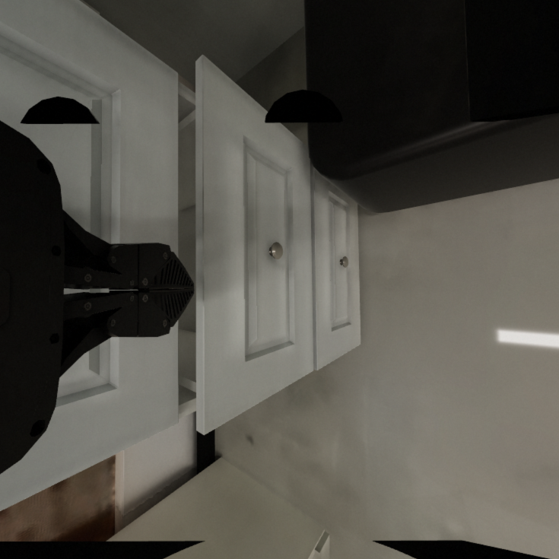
(1) Okay, the spot at pixel <288, 282> versus the white desk drawer near <338, 321>: which one's closer to the camera?
Solution: spot at pixel <288, 282>
(2) depth from camera for the spot at pixel <39, 316>
Report lengths in millimetres. Digits only.
Solution: 59
(3) Not the pixel distance, the real one: how far is the white desk drawer near <338, 321> from the spot at pixel <39, 316>? Report lengths in millimetres. Digits only.
Solution: 483
(4) From the camera, how far is the spot at pixel <430, 33>? Report lengths in millimetres. Digits only.
Solution: 271
(5) Is the spot at pixel <159, 112> more than 100mm from where the picture was taken?
Solution: Yes
